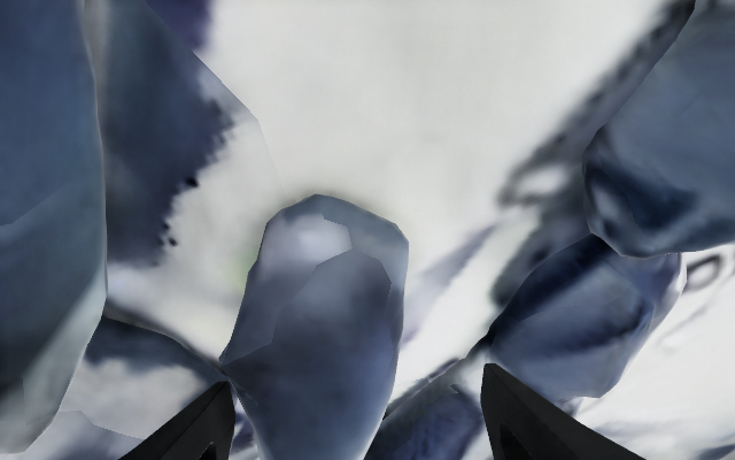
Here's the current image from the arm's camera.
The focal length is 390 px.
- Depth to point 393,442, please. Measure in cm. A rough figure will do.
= 17
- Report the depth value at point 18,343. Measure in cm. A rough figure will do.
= 7
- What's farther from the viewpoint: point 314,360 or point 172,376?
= point 172,376
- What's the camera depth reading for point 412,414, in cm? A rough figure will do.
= 17
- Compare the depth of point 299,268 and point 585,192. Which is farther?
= point 585,192
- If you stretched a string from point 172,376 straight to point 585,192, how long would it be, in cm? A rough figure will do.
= 15
